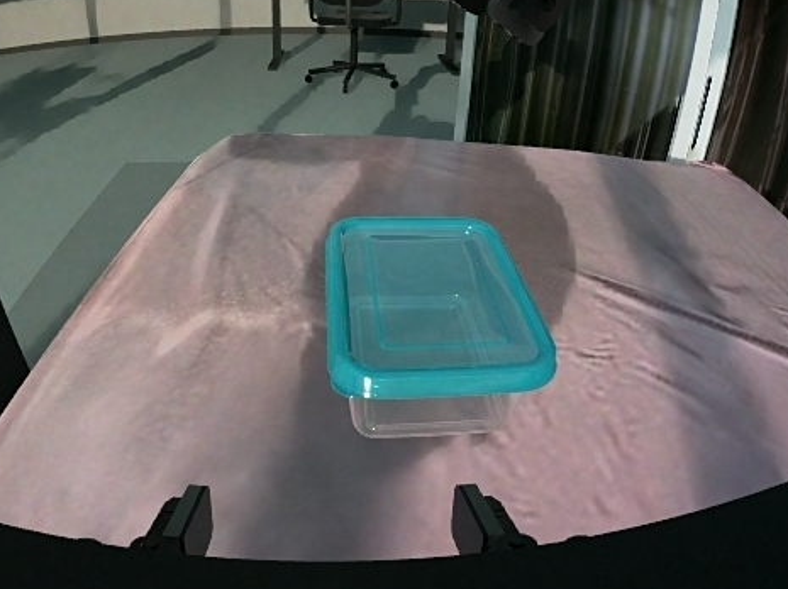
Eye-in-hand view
In the camera picture, the jaws need to travel toward the turquoise-rimmed lid near 488,330 by going up.
Measured left/right from the fingertips, the turquoise-rimmed lid near 488,330 sits 3 inches right.
Moving straight along its axis, the tool tip reaches the level of the turquoise-rimmed lid near 488,330 after 3 inches.
